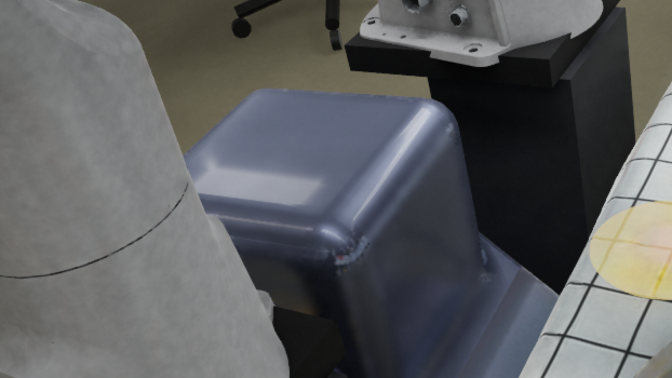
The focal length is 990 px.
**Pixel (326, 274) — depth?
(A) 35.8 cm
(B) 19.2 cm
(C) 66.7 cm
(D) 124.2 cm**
(C) 66.7 cm

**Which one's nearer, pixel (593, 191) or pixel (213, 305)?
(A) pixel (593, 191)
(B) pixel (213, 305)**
(B) pixel (213, 305)

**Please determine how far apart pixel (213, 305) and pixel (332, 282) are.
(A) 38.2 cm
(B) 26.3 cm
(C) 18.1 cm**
(C) 18.1 cm

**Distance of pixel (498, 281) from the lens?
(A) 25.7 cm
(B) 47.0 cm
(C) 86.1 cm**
(C) 86.1 cm

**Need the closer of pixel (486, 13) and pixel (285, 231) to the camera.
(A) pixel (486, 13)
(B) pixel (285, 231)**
(B) pixel (285, 231)

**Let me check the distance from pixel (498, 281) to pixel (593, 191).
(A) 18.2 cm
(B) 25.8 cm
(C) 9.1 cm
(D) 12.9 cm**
(D) 12.9 cm

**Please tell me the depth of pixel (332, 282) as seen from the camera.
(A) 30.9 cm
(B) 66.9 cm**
(B) 66.9 cm

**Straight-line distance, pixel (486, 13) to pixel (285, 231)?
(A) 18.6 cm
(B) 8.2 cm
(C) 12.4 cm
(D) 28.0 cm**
(D) 28.0 cm

